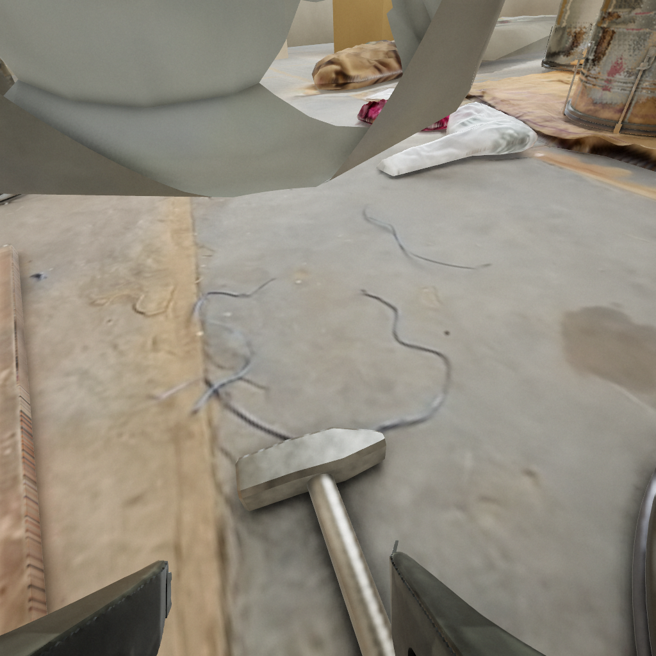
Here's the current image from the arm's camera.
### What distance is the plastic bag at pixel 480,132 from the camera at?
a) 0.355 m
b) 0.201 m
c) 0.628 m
c) 0.628 m

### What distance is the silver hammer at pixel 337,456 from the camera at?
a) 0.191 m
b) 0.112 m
a) 0.191 m

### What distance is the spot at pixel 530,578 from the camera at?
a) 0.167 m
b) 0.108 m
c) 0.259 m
a) 0.167 m

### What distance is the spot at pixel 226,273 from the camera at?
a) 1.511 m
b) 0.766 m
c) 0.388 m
c) 0.388 m

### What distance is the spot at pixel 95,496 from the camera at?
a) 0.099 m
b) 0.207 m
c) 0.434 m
b) 0.207 m

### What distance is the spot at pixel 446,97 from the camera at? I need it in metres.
0.017 m

